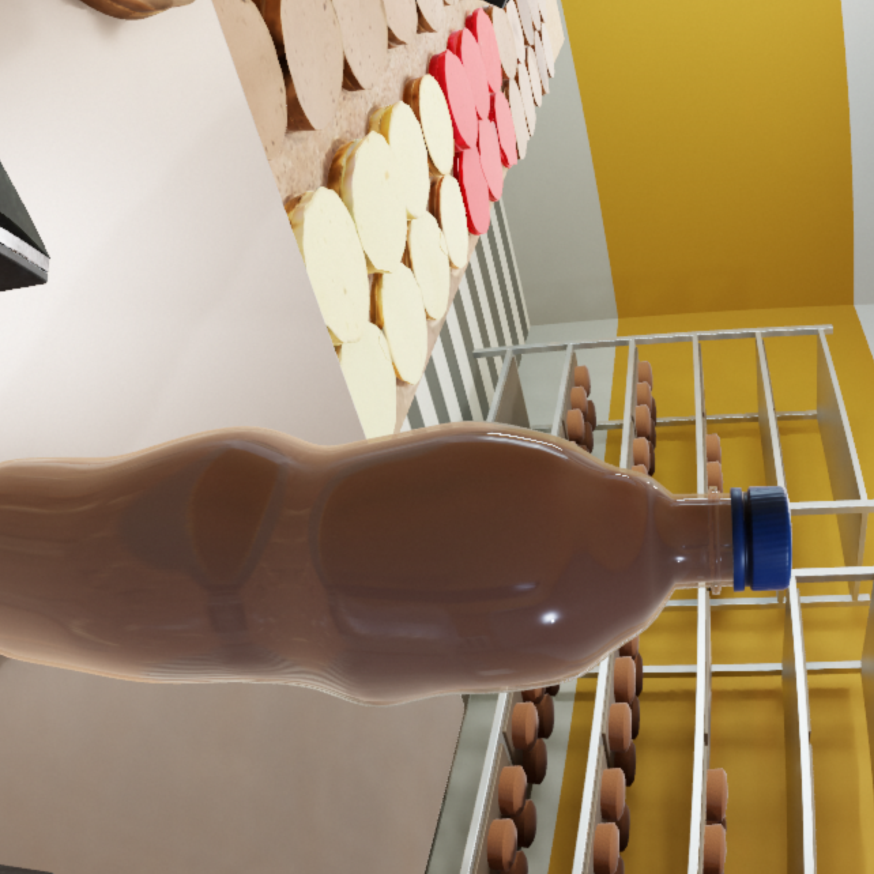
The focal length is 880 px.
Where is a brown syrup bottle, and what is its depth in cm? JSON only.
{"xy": [449, 556], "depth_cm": 21.2}
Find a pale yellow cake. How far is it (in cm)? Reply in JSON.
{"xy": [380, 210], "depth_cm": 88.8}
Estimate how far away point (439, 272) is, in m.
1.129
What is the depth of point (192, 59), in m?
0.442
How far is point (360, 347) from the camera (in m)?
0.874
